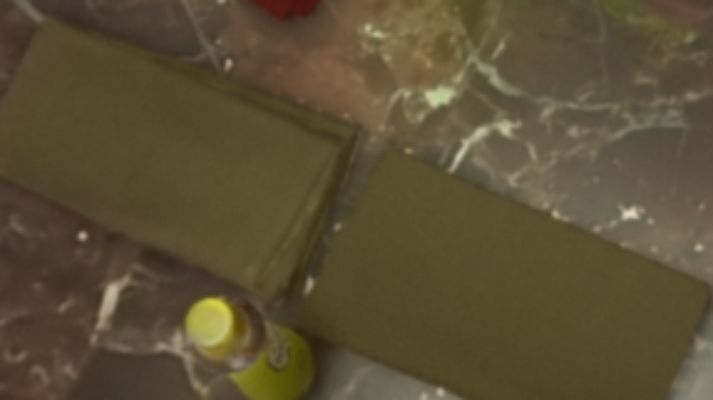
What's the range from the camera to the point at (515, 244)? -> I'd estimate 1.92 m.
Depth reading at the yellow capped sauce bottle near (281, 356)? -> Somewhere near 1.86 m.
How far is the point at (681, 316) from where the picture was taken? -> The point at (681, 316) sits about 1.89 m away.
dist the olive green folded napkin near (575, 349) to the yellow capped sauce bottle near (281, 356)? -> About 0.20 m, straight-line.
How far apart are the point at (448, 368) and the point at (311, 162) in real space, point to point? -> It comes to 0.17 m.
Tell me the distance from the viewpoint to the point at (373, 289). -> 1.94 m.
